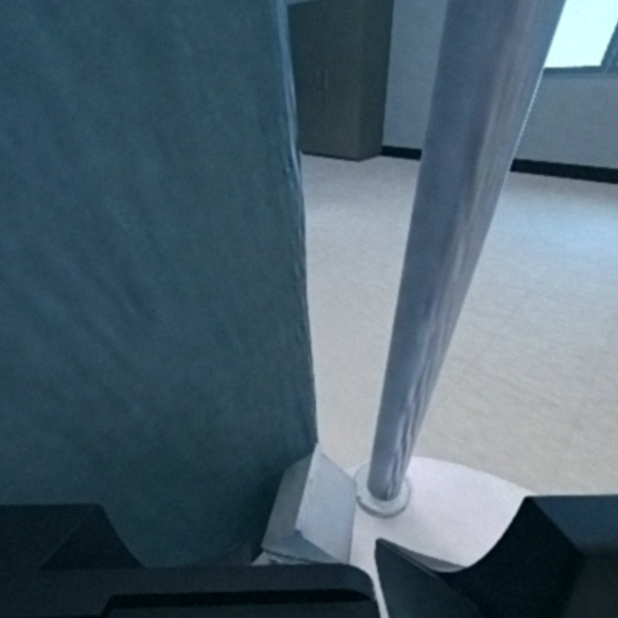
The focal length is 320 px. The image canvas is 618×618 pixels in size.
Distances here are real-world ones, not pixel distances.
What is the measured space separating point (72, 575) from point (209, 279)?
0.073m

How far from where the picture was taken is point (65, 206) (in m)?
0.067

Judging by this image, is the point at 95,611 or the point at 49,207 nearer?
the point at 95,611

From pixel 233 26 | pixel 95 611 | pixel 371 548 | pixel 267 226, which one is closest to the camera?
pixel 95 611

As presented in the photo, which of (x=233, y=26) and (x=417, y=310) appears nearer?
(x=233, y=26)

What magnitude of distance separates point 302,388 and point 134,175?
0.349ft

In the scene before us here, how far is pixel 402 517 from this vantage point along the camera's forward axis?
0.187 metres

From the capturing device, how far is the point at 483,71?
0.079 meters

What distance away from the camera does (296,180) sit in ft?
0.352

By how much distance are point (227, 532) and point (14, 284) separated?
0.144 m

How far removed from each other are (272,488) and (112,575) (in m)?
0.148

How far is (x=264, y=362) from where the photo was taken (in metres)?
0.123

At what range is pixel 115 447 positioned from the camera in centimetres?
8.8

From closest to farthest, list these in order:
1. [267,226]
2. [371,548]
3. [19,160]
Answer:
[19,160] → [267,226] → [371,548]

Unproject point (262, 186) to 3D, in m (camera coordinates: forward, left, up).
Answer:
(0.099, 0.012, 0.032)

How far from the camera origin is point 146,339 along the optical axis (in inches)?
3.38

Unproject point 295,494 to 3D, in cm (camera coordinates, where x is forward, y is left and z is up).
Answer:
(12.5, 0.5, -8.3)

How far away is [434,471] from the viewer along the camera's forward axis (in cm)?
21.4

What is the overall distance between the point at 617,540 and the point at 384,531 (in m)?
0.187

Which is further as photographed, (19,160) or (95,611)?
(19,160)

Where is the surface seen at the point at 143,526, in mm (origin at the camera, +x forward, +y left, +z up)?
(103, 59, -80)

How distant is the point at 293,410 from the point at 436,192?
0.355 feet

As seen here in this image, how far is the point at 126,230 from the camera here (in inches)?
3.00
